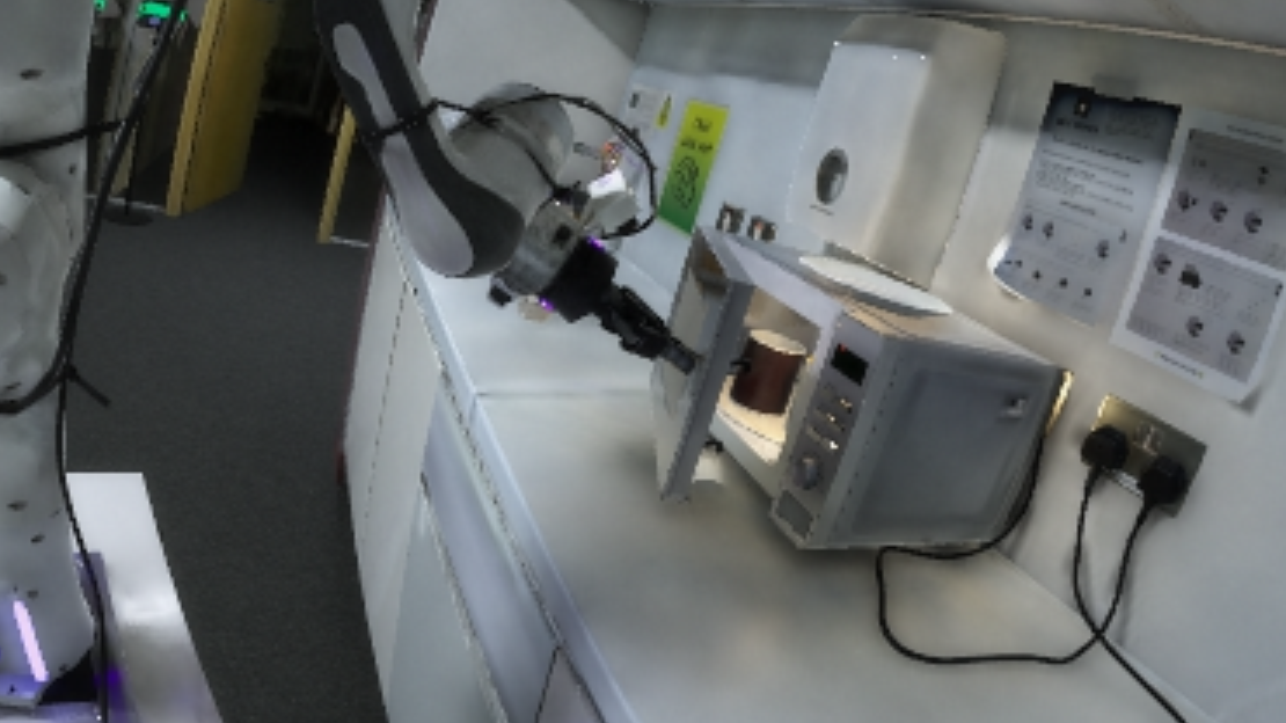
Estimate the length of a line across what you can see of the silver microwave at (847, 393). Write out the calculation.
True span ≈ 25.8 cm
Opposite edges: (794, 545), (878, 309)
Span in pixels = √((878 - 794)² + (545 - 309)²) = 251 px
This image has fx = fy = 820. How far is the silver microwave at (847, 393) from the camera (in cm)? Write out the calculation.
Distance = focal length × true span / span in pixels = 820 × 25.8 / 251 = 84.3 cm
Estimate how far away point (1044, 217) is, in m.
0.969
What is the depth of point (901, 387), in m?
0.777
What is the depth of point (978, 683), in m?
0.659
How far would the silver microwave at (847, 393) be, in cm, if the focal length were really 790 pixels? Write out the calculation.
Distance = focal length × true span / span in pixels = 790 × 25.8 / 251 = 81.2 cm
